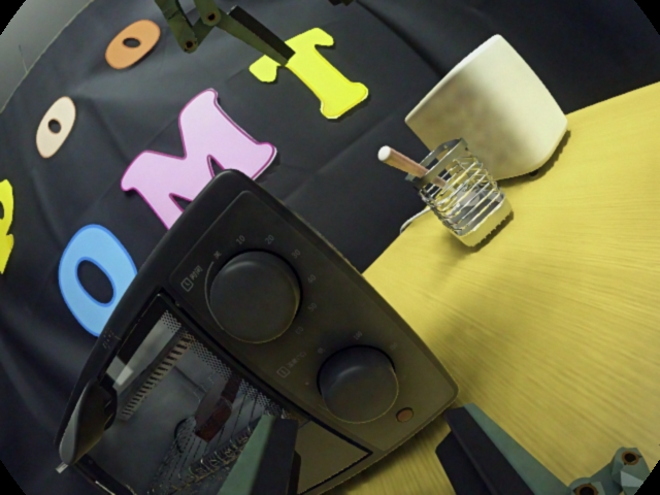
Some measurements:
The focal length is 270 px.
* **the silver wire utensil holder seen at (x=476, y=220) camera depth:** 0.301m
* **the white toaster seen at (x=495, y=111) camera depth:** 0.239m
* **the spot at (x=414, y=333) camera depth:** 0.123m
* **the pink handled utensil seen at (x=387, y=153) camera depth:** 0.222m
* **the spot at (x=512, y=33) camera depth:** 0.473m
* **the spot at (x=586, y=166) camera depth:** 0.181m
